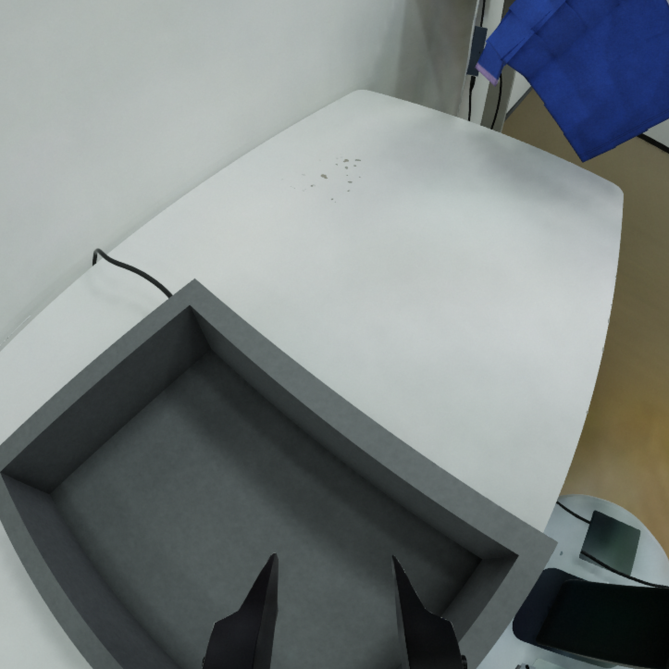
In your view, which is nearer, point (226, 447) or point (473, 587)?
point (473, 587)

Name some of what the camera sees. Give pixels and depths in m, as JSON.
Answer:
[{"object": "polo shirt", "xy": [600, 93], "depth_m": 0.507}]

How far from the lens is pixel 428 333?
403 mm

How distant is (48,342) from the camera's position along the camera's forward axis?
0.39m

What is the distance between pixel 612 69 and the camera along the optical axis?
0.46 m

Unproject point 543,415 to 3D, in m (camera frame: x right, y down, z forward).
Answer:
(0.204, 0.084, 0.347)

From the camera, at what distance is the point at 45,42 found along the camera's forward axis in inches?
9.75

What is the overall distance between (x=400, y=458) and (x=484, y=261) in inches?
11.86

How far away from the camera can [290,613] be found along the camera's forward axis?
257mm

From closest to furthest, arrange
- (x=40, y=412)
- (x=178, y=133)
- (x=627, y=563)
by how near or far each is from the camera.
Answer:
(x=40, y=412) → (x=178, y=133) → (x=627, y=563)

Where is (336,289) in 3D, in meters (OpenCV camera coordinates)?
(0.002, -0.050, 0.436)

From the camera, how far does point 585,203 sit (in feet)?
1.74

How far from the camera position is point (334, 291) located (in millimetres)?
435

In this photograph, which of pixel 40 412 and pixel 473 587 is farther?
pixel 40 412

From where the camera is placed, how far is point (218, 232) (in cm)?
49.0

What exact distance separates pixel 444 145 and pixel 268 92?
31.8cm

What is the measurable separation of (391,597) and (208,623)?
14.6 cm

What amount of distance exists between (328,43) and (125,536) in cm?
80.7
